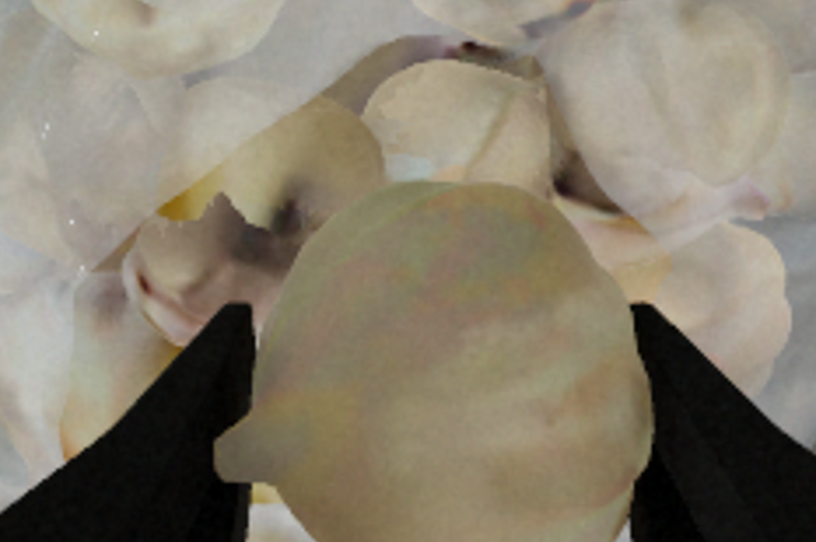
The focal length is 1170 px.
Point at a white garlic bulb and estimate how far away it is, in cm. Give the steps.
Position in the image: (495, 491)
Opposite edges: (277, 298), (633, 485)
Size in pixels = sqrt((633 - 277)**2 + (485 - 298)**2) = 402 px
True size ~ 4.0 cm
Distance = focal length * true size / size in pixels = 1170 * 4.0 / 402 = 11.6 cm
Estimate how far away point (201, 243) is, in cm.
19.6
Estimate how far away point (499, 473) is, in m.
0.108
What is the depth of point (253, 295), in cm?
19.9
